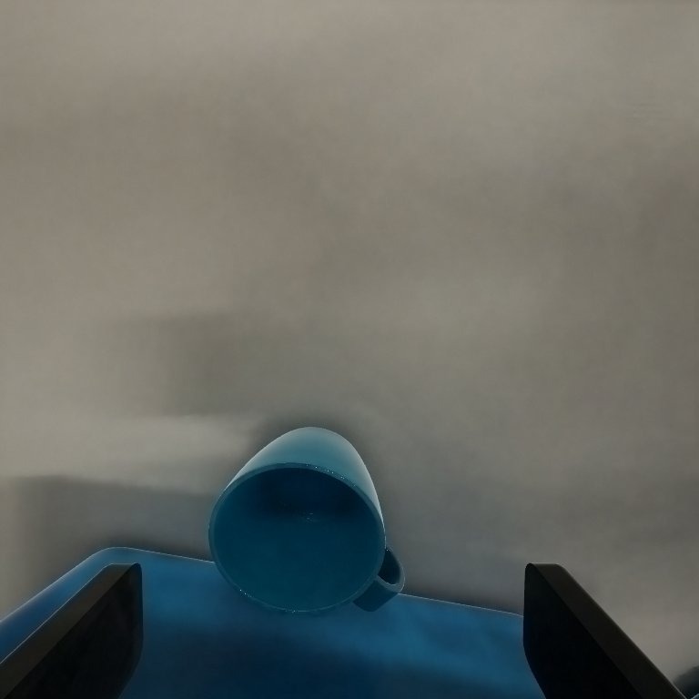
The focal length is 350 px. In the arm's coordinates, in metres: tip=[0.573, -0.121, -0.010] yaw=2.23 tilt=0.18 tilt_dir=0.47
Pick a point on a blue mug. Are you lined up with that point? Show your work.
Blue mug: pixel (313, 508)
Going straight down, the gripper lands at: (346, 449)
Gap right in the image ≈ -0.015 m
Gap up in the image ≈ -0.033 m
Image right, in the arm's axes = (cos(yaw), sin(yaw)) = (cos(2.23), sin(2.23)) = (-0.612, 0.790)
Image up, in the arm's axes = (-sin(yaw), cos(yaw)) = (-0.790, -0.612)
Move = gap right * image right + gap up * image up = -0.015 * (-0.612, 0.790) + (-0.033) * (-0.790, -0.612) = (0.035, 0.008) m
New position = tip + move = (0.573, -0.121) + (0.035, 0.008) = (0.608, -0.113) m
Length of the move = sqrt(0.035^2 + 0.008^2) = 0.036 m
Lined up (within 0.02 m)? 0.036 >= 0.02, so no
